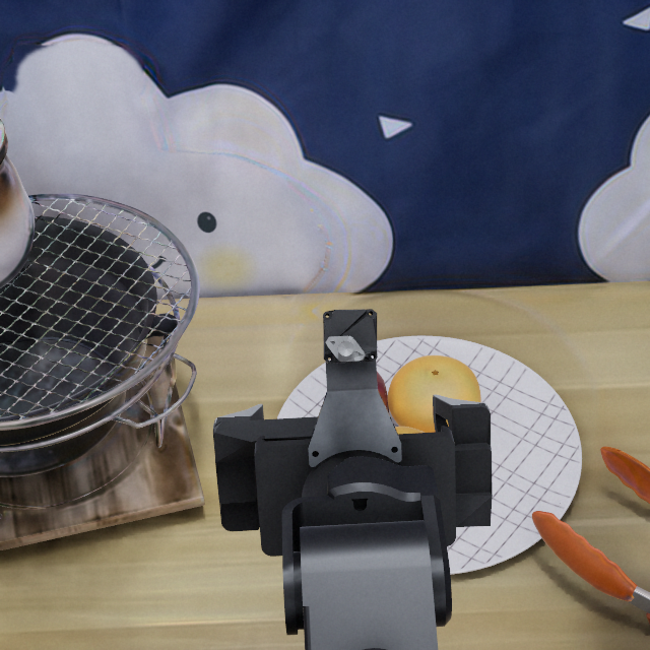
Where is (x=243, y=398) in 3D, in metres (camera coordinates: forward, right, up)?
(1.129, -0.070, -0.063)

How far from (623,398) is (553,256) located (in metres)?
0.16

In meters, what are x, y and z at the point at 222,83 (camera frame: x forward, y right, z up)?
(1.089, -0.085, 0.200)

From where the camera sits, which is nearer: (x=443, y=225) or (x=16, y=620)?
(x=16, y=620)

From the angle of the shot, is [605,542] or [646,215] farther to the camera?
[646,215]

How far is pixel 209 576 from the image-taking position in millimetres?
997

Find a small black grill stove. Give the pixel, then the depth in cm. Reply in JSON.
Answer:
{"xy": [48, 437], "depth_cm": 95.6}

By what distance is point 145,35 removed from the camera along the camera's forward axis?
1047mm

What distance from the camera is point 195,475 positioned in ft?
3.39

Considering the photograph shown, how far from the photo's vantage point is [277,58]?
1.07 m

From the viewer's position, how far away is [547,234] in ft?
3.89

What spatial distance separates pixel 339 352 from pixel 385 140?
0.53m

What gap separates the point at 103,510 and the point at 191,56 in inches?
14.38

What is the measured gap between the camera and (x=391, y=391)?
1.07 m

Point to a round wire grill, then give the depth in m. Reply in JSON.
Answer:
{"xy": [181, 250], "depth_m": 1.010}

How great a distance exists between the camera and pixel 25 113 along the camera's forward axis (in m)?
1.10

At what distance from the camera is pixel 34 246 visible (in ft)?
3.37

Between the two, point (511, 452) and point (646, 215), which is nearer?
point (511, 452)

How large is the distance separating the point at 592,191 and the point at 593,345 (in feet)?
0.45
